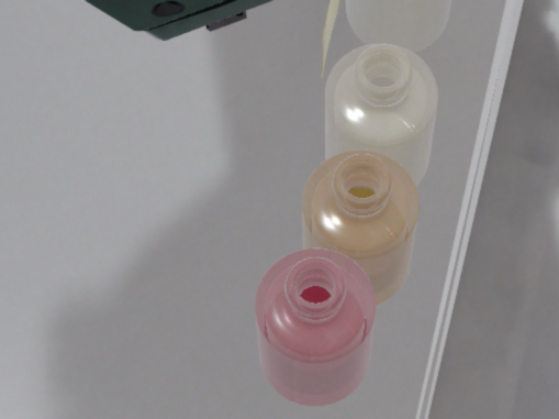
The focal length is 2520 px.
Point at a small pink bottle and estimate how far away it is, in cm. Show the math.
Location: (334, 340)
Endpoints: (256, 327), (374, 327)
Size in pixels = 374 − 256 = 118 px
Real size ≈ 2.5 cm
Depth = focal length × real size ÷ size in pixels = 2520 × 2.5 ÷ 118 = 53.4 cm
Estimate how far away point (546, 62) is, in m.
0.59
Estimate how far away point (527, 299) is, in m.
0.57
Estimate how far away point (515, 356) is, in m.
0.57
